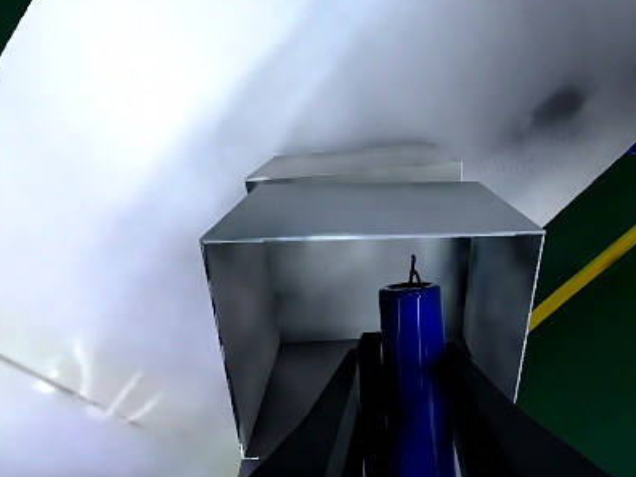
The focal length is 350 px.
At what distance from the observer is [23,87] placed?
233 millimetres

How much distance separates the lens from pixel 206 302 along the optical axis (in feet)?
0.912

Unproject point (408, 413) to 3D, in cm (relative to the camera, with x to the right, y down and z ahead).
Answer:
(2.5, 4.6, 9.1)

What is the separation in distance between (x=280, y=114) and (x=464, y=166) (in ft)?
0.399

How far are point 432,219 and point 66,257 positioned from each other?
10.15 inches

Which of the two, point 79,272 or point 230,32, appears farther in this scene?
point 79,272

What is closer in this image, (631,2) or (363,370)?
(363,370)

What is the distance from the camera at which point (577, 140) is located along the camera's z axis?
0.199m

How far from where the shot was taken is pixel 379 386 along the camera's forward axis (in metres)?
0.094

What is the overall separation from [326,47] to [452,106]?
8.2 centimetres

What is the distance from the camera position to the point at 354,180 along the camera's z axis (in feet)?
0.535

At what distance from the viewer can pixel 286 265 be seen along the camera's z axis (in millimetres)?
182

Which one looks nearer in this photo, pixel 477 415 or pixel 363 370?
pixel 477 415

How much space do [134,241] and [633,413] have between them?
5.948ft

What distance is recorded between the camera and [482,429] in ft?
0.203

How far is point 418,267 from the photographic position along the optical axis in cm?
17.4

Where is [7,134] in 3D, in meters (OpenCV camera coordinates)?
(-0.173, -0.062, 0.245)
